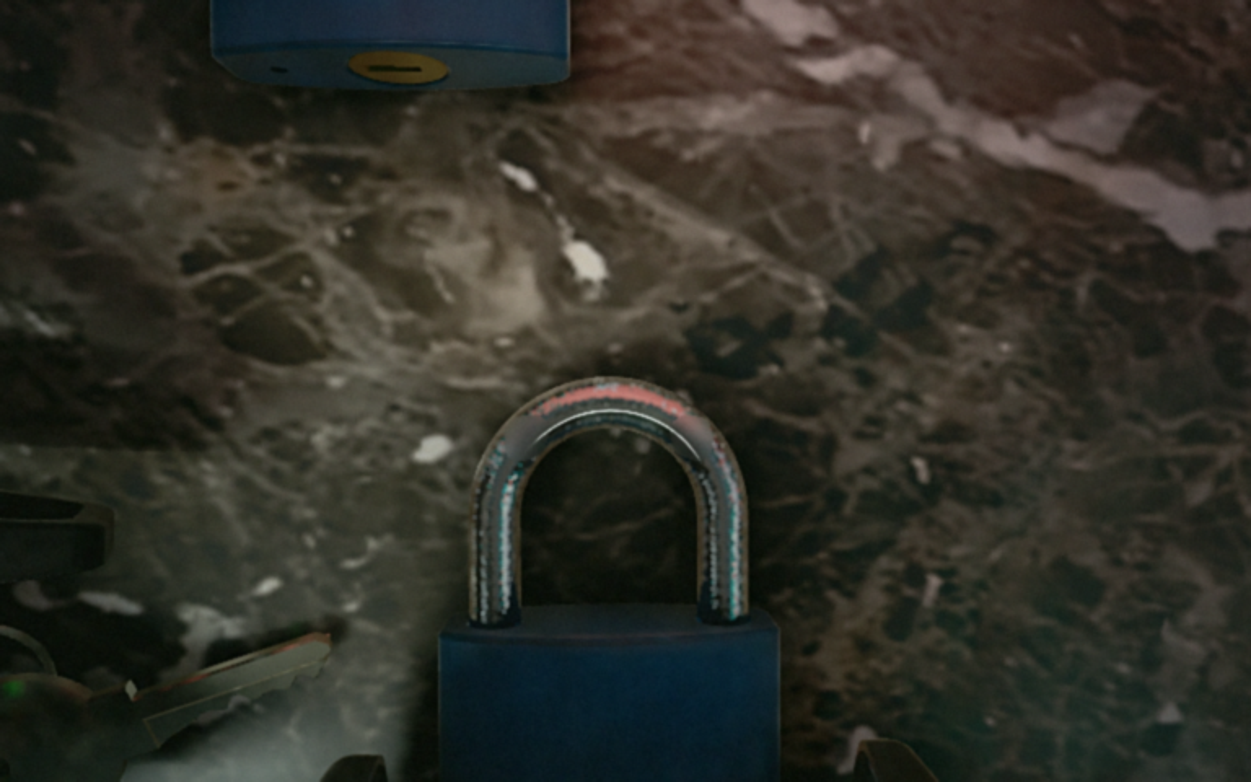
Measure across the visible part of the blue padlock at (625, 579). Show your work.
True size ~ 3.1 cm
Edge pixels: (469, 579), (747, 579)
Size in the image = 747 - 469 = 278 px
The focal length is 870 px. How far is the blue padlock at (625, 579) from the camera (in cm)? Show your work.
Distance from the camera = focal length * true size / size in the image = 870 * 3.1 / 278 = 9.7 cm
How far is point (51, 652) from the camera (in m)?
0.103
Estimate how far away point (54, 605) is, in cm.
10.3
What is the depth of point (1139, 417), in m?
0.108
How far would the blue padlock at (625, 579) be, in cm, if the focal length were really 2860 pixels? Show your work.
Distance from the camera = focal length * true size / size in the image = 2860 * 3.1 / 278 = 31.9 cm
